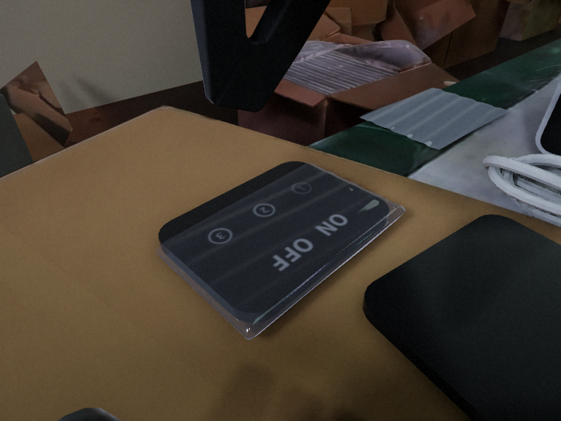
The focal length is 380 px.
Which is further into the scene, the white power cord at (x=543, y=206) or the grey ridged sheet at (x=436, y=124)?
grey ridged sheet
Depth to pixel (x=191, y=344), please. I need it in cm. Number only.
12.1
Estimate depth: pixel (x=358, y=319). I need it in cm. Number only.
12.9
From the camera, how far is pixel (x=431, y=276), in cm? Number only.
13.7
Hey, which is nearer the camera, pixel (x=384, y=294) or pixel (x=104, y=244)?
pixel (x=384, y=294)
